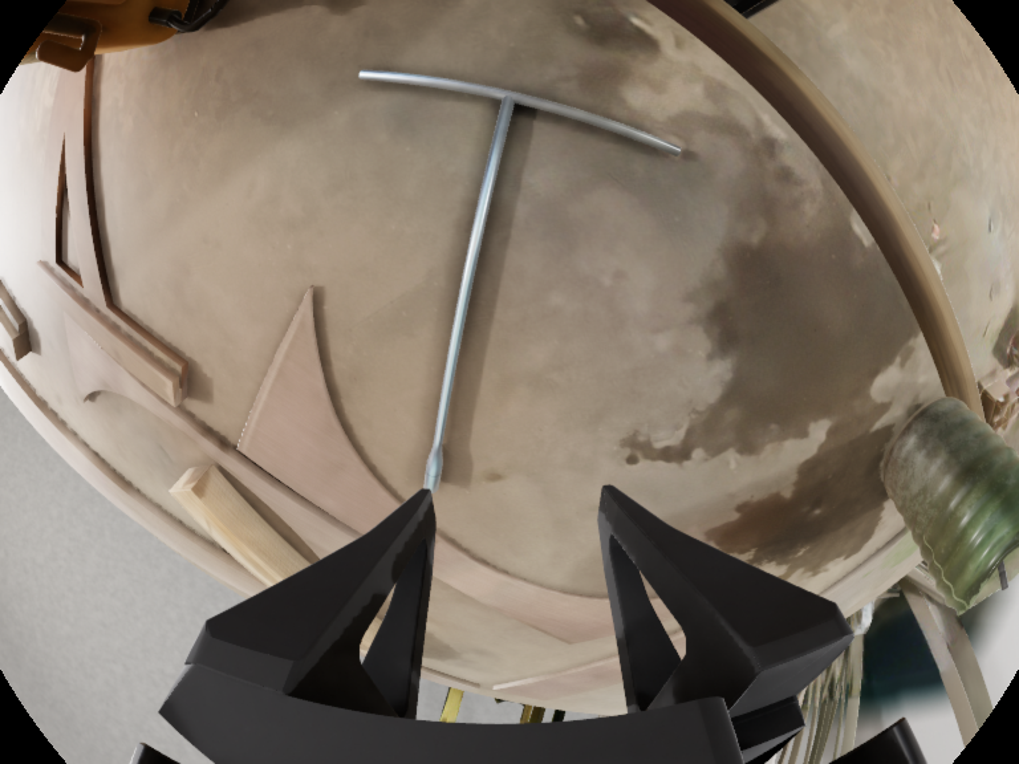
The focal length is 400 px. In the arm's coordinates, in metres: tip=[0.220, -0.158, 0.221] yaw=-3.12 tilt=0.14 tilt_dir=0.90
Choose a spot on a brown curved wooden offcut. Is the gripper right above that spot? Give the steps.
Brown curved wooden offcut: at (323, 471)
Going straight down, the gripper lands at: (533, 306)
Offset right in the image ≈ -0.192 m
Offset up in the image ≈ -0.155 m
Image right, in the arm's axes = (cos(yaw), sin(yaw)) = (cos(-3.12), sin(-3.12)) = (-1.000, -0.022)
Image up, in the arm's axes = (-sin(yaw), cos(yaw)) = (0.022, -1.000)
Move = offset right × image right + offset up × image up = -0.192 × (-1.000, -0.022) + (-0.155) × (0.022, -1.000) = (0.189, 0.159) m
Target = tip + move = (0.220, -0.158) + (0.189, 0.159) = (0.409, 0.001) m
Length of the move = √(0.189² + 0.159²) = 0.247 m
Lined up (within 0.02 m)? 0.247 ≥ 0.02, so no
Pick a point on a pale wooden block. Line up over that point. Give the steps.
Pale wooden block: at (270, 561)
Going straight down, the gripper lands at: (533, 306)
Offset right in the image ≈ -0.306 m
Offset up in the image ≈ -0.291 m
Image right, in the arm's axes = (cos(yaw), sin(yaw)) = (cos(-3.12), sin(-3.12)) = (-1.000, -0.022)
Image up, in the arm's axes = (-sin(yaw), cos(yaw)) = (0.022, -1.000)
Move = offset right × image right + offset up × image up = -0.306 × (-1.000, -0.022) + (-0.291) × (0.022, -1.000) = (0.300, 0.298) m
Target = tip + move = (0.220, -0.158) + (0.300, 0.298) = (0.520, 0.140) m
Length of the move = √(0.300² + 0.298²) = 0.423 m
Lined up before moving (within 0.02 m)? 0.423 ≥ 0.02, so no
